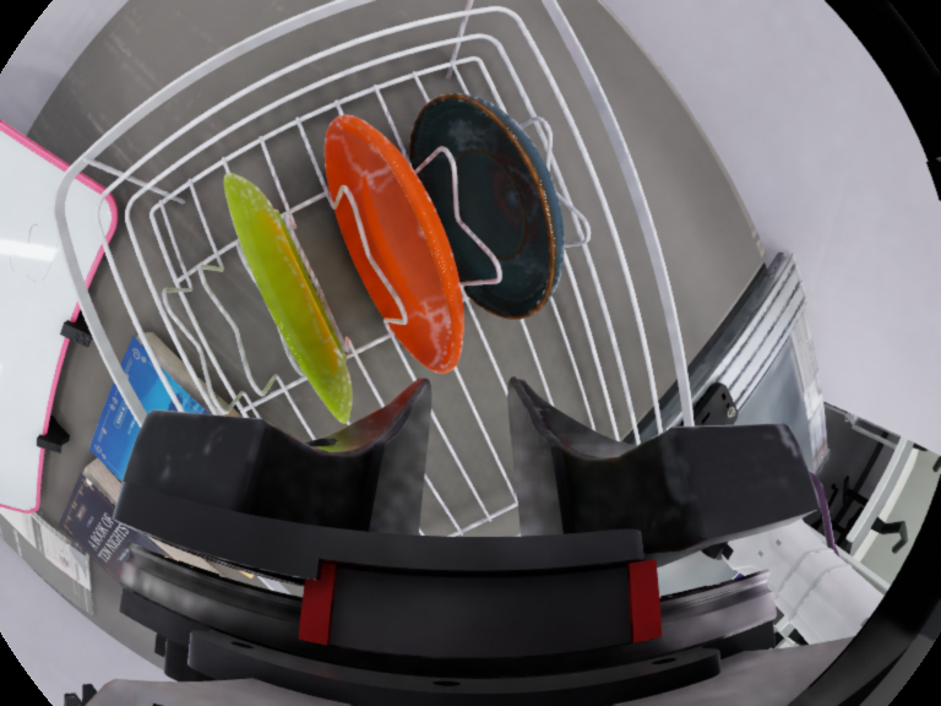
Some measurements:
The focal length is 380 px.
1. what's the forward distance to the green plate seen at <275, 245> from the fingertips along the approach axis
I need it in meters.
Roughly 0.028 meters.
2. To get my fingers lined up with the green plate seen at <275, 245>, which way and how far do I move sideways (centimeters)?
Best guess: 7.6 centimeters to the left.
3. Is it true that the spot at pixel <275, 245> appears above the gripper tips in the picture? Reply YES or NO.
YES.
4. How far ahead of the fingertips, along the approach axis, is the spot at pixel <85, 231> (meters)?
0.090 meters ahead.
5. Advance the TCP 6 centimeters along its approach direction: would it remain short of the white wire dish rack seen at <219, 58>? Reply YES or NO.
YES
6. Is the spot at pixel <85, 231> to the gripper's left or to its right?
I'm going with left.
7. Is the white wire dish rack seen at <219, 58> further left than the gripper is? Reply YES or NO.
YES
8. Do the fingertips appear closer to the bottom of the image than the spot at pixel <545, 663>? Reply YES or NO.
NO.
